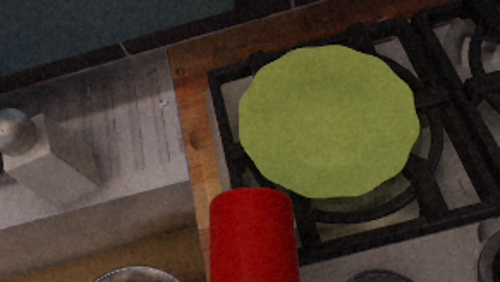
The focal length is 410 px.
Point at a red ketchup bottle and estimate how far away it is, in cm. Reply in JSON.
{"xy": [243, 253], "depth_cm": 14.8}
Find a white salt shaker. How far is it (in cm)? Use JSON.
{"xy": [45, 159], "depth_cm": 23.4}
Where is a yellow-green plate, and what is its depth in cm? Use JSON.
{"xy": [334, 95], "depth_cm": 24.1}
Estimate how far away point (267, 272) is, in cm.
14.4
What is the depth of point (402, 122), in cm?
22.4
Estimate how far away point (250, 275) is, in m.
0.143
